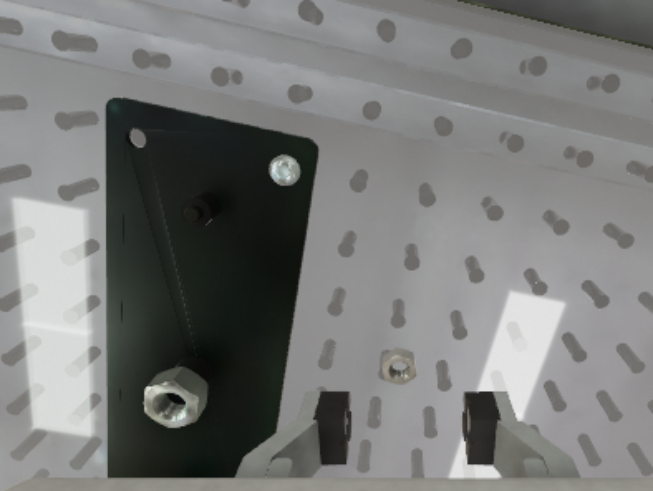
Question: Between the metal hex nut @ x=168, y=380 and the small metal nut @ x=395, y=357, what's the distance (mm)?
Answer: approximately 82 millimetres

Question: What's the distance between the point at x=209, y=262 and the point at x=267, y=294 (mm)?
Answer: approximately 24 millimetres

Question: How far from the camera would you say the metal hex nut @ x=168, y=380 is (mm)?
Answer: approximately 178 millimetres

